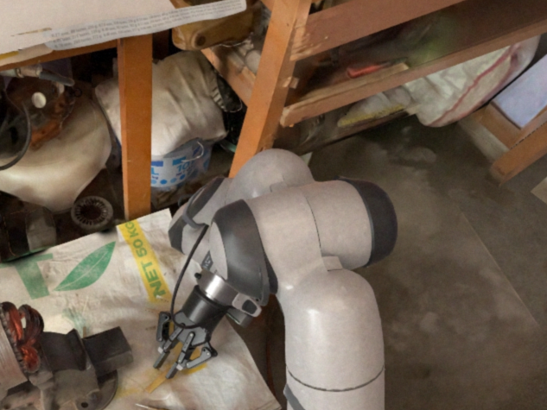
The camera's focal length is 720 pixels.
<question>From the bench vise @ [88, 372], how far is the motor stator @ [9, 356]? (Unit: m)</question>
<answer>0.21 m</answer>
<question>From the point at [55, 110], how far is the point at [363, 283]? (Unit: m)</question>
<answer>1.05 m</answer>
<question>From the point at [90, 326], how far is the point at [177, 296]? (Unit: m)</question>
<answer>0.19 m</answer>
